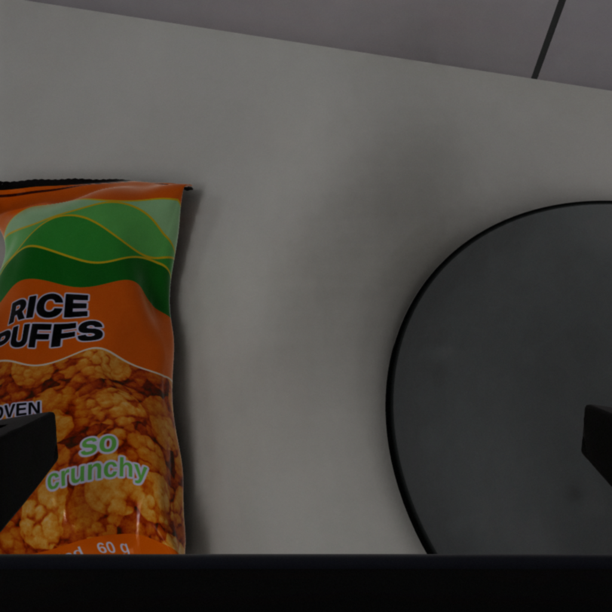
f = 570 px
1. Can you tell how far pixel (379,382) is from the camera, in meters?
Maybe 0.268m.
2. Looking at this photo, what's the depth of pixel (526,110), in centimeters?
Estimated at 34.8cm.
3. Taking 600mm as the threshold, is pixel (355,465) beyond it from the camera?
no
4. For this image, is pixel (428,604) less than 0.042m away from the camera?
yes
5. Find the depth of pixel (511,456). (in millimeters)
Estimated at 243mm.
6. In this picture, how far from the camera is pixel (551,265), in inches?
It's roughly 11.1in from the lens.
